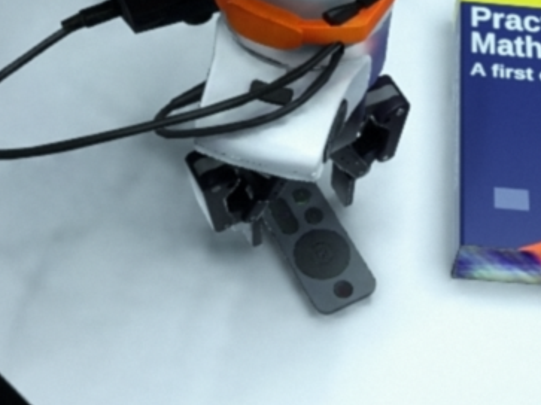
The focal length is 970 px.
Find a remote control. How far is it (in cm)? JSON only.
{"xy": [307, 215], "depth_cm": 67.3}
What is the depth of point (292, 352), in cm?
62.7
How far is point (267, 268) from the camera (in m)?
0.66
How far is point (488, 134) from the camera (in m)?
0.68
